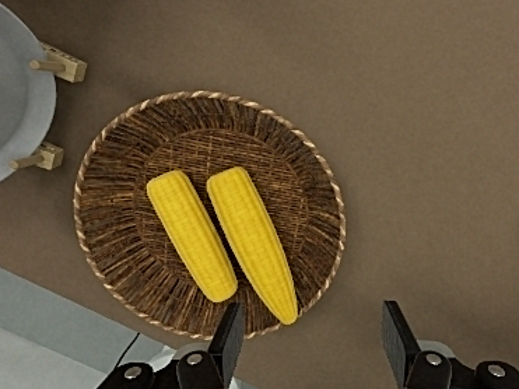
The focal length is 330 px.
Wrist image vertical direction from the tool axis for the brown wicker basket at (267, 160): up
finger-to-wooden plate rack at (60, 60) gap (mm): 332
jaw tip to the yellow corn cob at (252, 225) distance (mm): 169
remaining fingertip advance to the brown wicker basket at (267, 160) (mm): 210
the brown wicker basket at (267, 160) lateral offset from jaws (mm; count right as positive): -46
